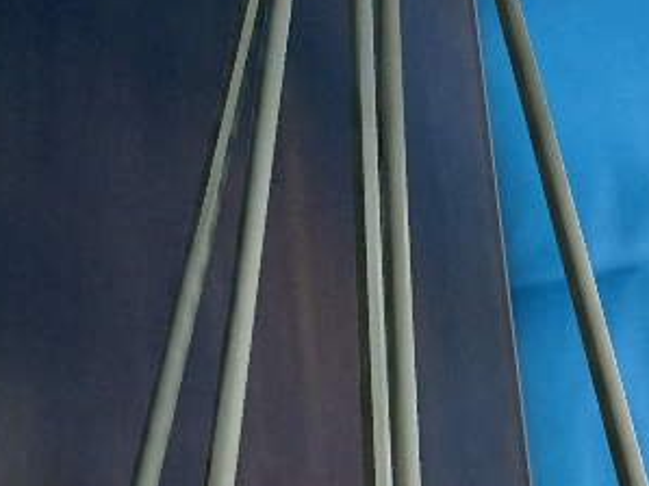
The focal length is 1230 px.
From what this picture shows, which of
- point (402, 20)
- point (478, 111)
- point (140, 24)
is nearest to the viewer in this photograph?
point (140, 24)

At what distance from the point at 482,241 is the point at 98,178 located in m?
0.18

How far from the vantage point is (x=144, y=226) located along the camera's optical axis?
0.24 metres

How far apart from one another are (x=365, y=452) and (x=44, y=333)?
0.426 feet

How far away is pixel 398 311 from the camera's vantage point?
3.68 inches

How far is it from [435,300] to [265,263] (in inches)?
3.37

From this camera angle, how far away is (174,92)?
25.7 cm

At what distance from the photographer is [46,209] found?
0.704 ft

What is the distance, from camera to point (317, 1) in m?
0.33

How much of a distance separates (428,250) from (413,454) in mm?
262

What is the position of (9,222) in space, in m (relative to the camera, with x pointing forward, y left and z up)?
(0.206, 0.052, 0.003)

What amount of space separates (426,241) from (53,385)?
0.535 ft

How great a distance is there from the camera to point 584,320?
3.60 inches

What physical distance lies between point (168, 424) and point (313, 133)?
219mm

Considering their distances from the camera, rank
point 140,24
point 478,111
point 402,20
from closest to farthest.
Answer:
point 140,24, point 402,20, point 478,111

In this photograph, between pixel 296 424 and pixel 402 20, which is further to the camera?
pixel 402 20

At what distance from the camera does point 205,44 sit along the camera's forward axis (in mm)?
272

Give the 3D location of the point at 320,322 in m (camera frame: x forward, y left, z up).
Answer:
(0.286, 0.001, -0.018)

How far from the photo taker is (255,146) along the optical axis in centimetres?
9.8

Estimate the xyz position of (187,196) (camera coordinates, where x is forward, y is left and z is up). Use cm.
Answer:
(25.2, 2.8, 1.0)

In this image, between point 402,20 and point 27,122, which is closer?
point 27,122

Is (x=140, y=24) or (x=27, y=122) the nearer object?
(x=27, y=122)

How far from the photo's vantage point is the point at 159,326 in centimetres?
23.4
